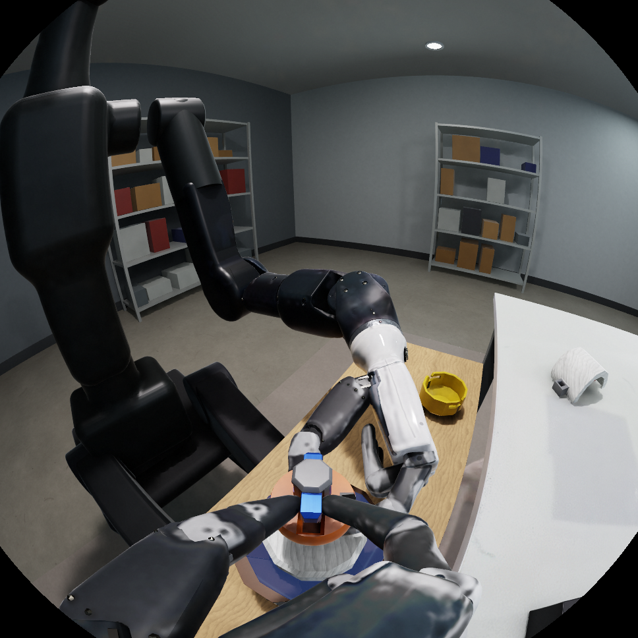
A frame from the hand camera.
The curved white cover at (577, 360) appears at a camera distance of 24 cm.
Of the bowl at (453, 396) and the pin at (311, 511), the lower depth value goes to the pin.
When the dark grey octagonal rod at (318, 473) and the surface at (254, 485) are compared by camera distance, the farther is the surface at (254, 485).
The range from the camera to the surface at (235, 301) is 38 cm.
